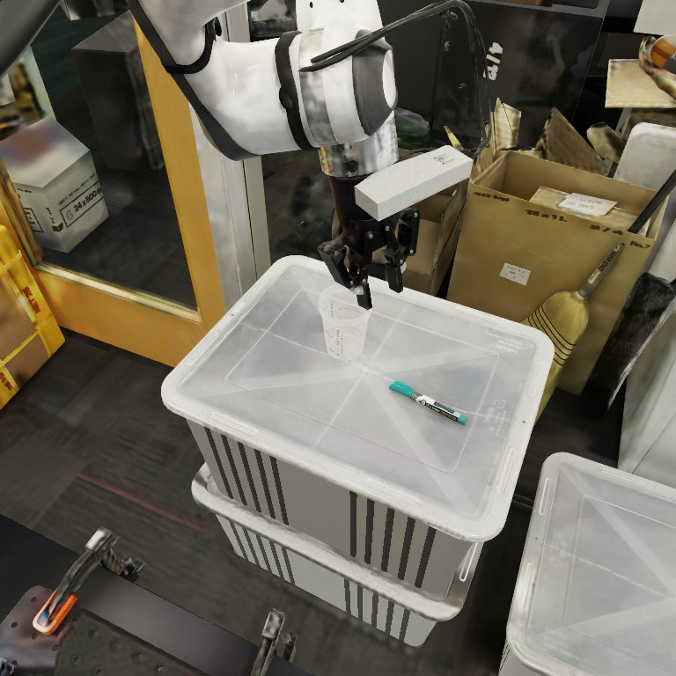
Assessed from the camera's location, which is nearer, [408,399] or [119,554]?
[408,399]

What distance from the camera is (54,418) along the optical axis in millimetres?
1645

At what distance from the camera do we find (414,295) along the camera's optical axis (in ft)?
3.605

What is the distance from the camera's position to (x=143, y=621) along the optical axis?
55.8 cm

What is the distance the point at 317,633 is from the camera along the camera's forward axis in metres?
1.244

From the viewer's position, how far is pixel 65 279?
1689mm

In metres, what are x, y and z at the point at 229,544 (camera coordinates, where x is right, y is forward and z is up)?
(-0.267, 1.384, -0.508)

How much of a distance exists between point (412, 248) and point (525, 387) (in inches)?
14.51

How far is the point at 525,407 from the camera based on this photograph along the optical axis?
2.978 ft

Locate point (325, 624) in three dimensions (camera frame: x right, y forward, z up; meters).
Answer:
(-0.029, 1.257, -0.640)

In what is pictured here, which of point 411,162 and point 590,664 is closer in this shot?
point 411,162

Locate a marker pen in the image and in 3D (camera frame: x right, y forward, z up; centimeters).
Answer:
(431, 403), at (15.2, 91.1, -10.6)

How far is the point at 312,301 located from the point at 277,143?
59.7 centimetres

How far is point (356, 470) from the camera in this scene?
32.31 inches

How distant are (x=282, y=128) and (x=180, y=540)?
3.858ft

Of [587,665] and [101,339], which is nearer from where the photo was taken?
[587,665]

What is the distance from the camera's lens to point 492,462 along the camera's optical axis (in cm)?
84.2

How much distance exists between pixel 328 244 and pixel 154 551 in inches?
41.14
